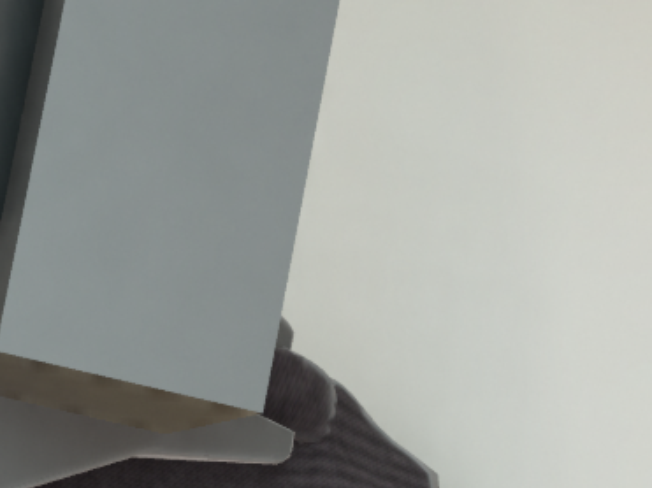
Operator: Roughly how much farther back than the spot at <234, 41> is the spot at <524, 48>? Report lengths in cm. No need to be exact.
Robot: The gap is 21 centimetres.
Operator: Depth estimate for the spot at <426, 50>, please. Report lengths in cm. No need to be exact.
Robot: 57 centimetres from the camera.
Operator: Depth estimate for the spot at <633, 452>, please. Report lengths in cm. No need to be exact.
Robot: Roughly 56 centimetres.
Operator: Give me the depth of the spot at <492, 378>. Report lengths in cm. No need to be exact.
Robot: Estimated at 56 centimetres.
